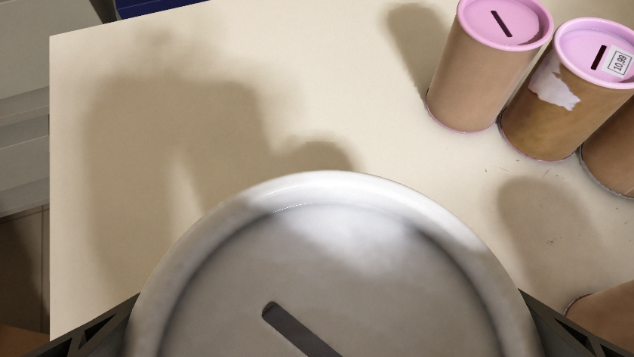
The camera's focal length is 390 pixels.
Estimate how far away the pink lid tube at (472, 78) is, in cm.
32.6
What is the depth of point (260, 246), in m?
0.08
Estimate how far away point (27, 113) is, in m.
0.81
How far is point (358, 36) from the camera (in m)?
0.44
